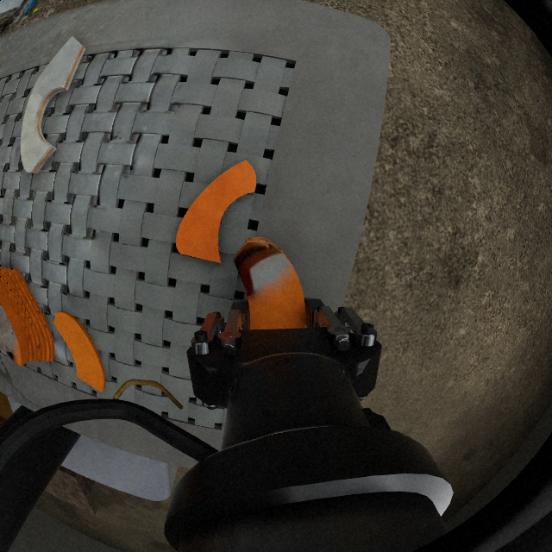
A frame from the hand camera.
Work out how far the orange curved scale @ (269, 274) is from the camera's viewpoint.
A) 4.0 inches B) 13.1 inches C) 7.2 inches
C) 7.2 inches
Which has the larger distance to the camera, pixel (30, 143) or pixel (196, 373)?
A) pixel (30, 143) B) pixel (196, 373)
A) pixel (30, 143)
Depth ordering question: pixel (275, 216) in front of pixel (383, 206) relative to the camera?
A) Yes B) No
A) Yes
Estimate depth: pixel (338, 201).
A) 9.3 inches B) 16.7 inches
A) 9.3 inches
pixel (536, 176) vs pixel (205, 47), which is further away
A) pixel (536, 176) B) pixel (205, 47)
A) pixel (536, 176)
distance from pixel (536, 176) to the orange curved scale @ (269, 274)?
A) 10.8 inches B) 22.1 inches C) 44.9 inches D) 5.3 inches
C) 44.9 inches
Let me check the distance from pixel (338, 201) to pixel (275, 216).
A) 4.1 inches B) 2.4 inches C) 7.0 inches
B) 2.4 inches
